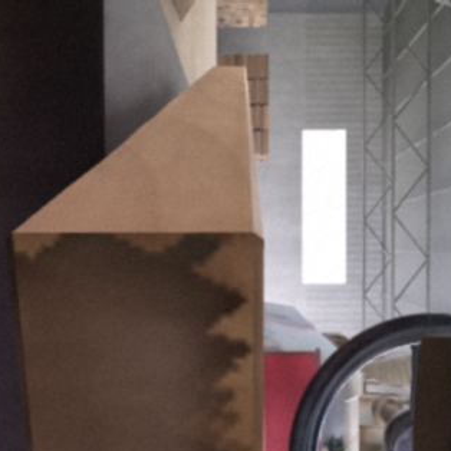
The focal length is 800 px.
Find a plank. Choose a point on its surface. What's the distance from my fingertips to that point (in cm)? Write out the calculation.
Where the fingertips would meet: pixel (183, 405), depth: about 9.0 cm
Plank: pixel (170, 273), depth: about 6.8 cm
Forward = object depth - fingertip depth = 6.8 - 9.0 = -2.2 cm
Right of the fingertips: about 0.0 cm
Down from the fingertips: about -1.5 cm
Distance = sqrt(forward^2 + right^2 + down^2) = sqrt((-2.2)^2 + 0.0^2 + (-1.5)^2) = 2.7 cm
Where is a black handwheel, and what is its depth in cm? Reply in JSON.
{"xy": [315, 402], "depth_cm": 61.3}
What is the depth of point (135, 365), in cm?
7.0
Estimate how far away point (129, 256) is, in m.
0.067
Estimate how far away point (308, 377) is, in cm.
68.9
